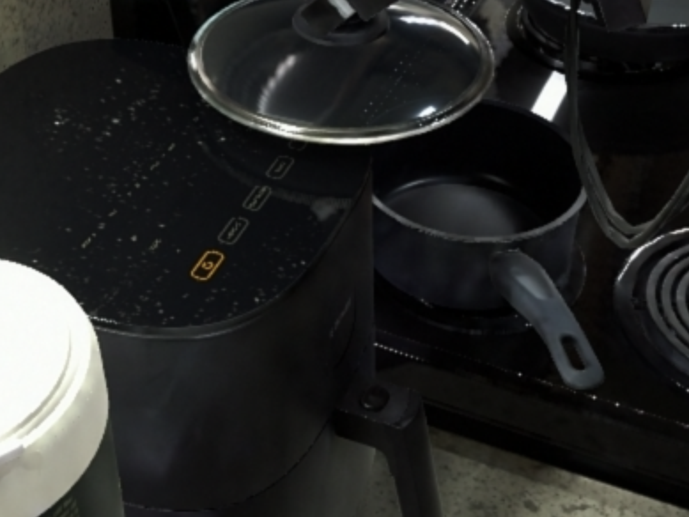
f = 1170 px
<question>Which of point x=147, y=347 or the frying pan at x=613, y=50 is the shorter distance from the camera? Use a full sentence.</question>
<answer>Looking at point x=147, y=347 and the frying pan at x=613, y=50, the camera sits closer to point x=147, y=347.</answer>
<question>Which of point x=170, y=45 or point x=431, y=165 is the shorter distance from the camera? Use a full sentence.</question>
<answer>Looking at point x=170, y=45 and point x=431, y=165, the camera sits closer to point x=170, y=45.</answer>
<question>What distance is there between point x=572, y=32 and the frying pan at x=613, y=50? Use a full sentence.</question>
<answer>The direct distance between point x=572, y=32 and the frying pan at x=613, y=50 works out to 454 mm.</answer>
<question>What's the z-distance of point x=307, y=466 from the camera? Use a full sentence.</question>
<answer>Looking through the camera, point x=307, y=466 is about 706 mm away.</answer>
<question>depth of point x=211, y=100
Use a full sentence.</question>
<answer>The camera sees point x=211, y=100 at a depth of 696 mm.</answer>
<question>If I'm looking through this camera, how far away is point x=572, y=32? Use a full sentence.</question>
<answer>Point x=572, y=32 appears at a camera distance of 770 mm.</answer>
